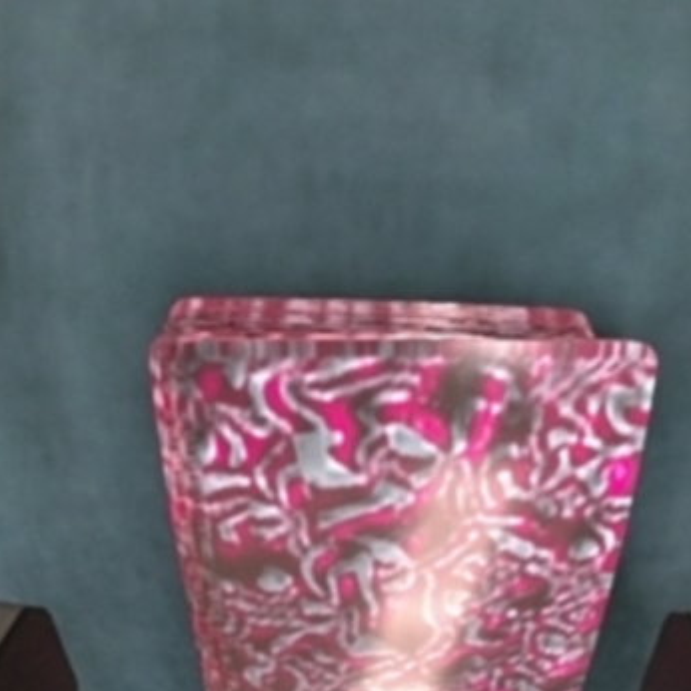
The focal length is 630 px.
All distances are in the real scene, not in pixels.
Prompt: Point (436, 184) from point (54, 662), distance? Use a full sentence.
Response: Taking depth into account, point (436, 184) and point (54, 662) are 8.4 centimeters apart.

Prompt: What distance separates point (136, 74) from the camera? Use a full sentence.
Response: Seen from the camera, point (136, 74) lies at a depth of 7.5 centimeters.

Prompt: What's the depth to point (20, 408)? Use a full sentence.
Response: The camera depth at point (20, 408) is 9.1 centimeters.

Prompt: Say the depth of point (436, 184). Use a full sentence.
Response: Seen from the camera, point (436, 184) lies at a depth of 7.8 centimeters.

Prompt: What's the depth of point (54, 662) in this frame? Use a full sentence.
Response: The range from the camera to point (54, 662) is 7.5 centimeters.

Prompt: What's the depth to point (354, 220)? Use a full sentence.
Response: Looking through the camera, point (354, 220) is about 8.0 centimeters away.

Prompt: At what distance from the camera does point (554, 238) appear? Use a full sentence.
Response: The distance between the camera and point (554, 238) comes out to 7.9 centimeters.

